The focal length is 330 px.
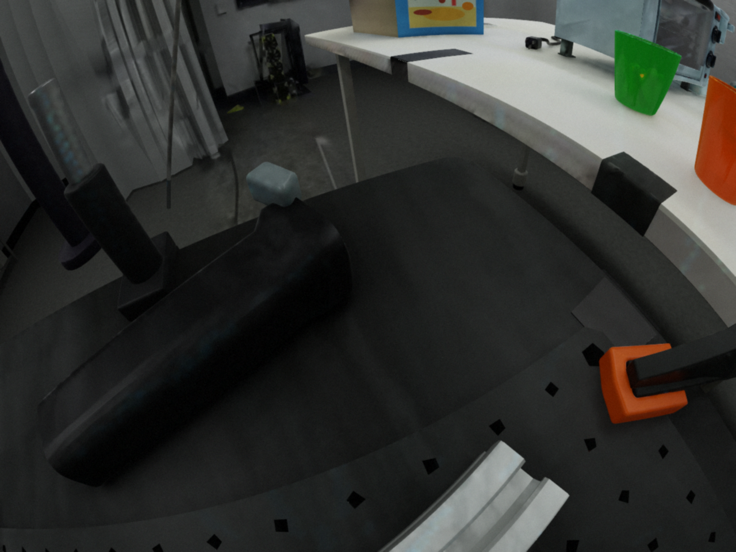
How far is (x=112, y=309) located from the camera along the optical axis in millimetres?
159

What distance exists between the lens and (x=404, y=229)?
17.8 cm

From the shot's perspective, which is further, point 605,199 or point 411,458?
point 605,199

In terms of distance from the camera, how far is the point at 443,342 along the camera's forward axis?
0.13 m

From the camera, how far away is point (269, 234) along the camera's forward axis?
0.13 meters

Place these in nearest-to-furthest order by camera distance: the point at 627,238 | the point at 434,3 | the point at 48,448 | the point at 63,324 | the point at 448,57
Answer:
1. the point at 48,448
2. the point at 63,324
3. the point at 448,57
4. the point at 434,3
5. the point at 627,238

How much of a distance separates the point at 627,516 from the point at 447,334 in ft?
0.34

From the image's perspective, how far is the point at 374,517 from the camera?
0.257ft

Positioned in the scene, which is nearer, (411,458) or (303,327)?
(411,458)

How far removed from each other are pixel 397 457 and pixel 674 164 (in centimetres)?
27.9

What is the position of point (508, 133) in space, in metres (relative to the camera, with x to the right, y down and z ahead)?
(0.122, -0.124, 0.245)

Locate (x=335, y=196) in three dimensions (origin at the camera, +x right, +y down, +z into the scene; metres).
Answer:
(-0.021, -0.051, 0.205)

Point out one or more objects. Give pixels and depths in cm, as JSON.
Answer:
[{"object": "green cup", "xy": [646, 98], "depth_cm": 20.6}]

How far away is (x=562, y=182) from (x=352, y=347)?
66.85 inches

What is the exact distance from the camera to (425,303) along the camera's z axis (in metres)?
0.14

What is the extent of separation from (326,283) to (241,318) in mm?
36

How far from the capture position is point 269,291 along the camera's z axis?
0.376 ft

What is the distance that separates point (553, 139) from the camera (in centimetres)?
20.1
